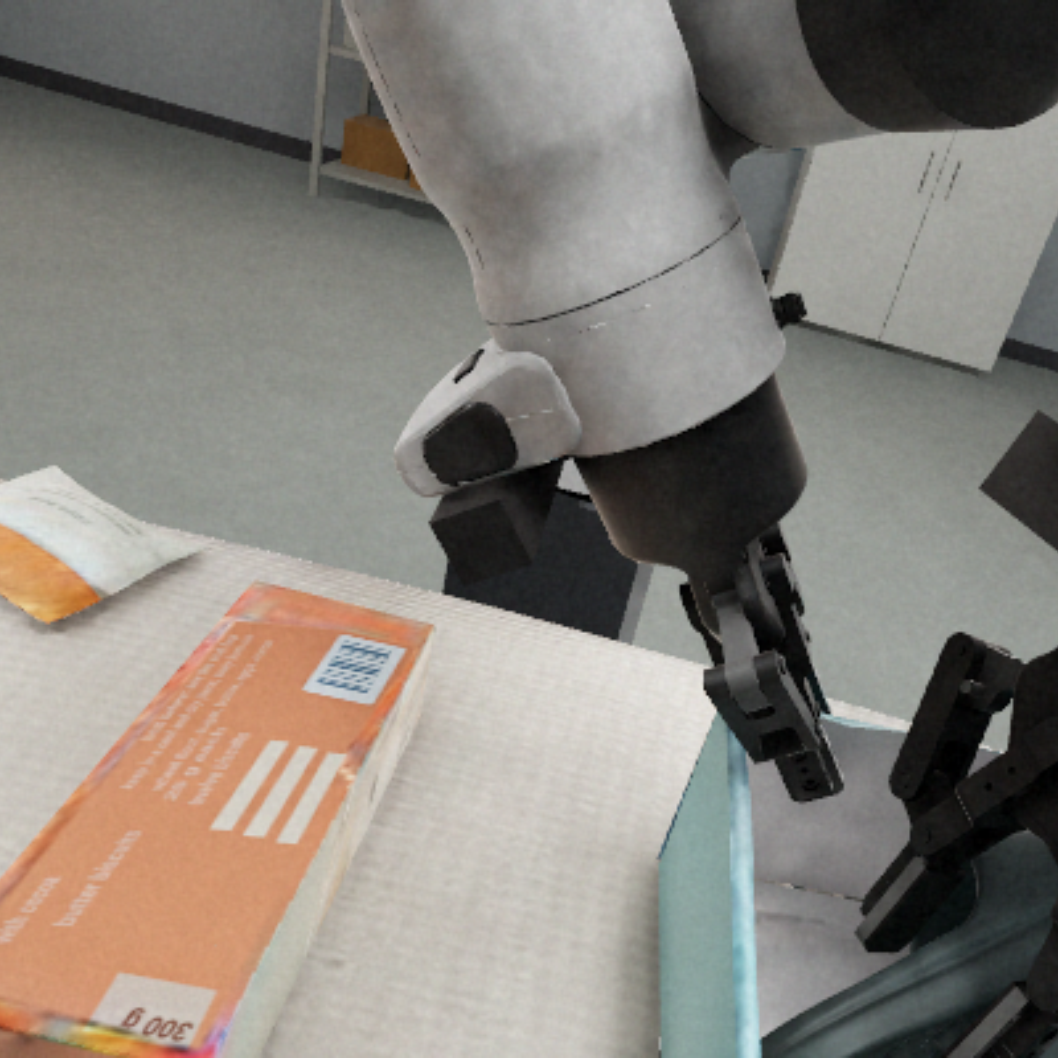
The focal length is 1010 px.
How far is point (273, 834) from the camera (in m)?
0.344
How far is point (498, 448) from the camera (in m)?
0.316
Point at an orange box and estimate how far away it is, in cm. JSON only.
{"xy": [109, 958], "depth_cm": 29.3}
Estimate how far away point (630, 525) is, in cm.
33.2
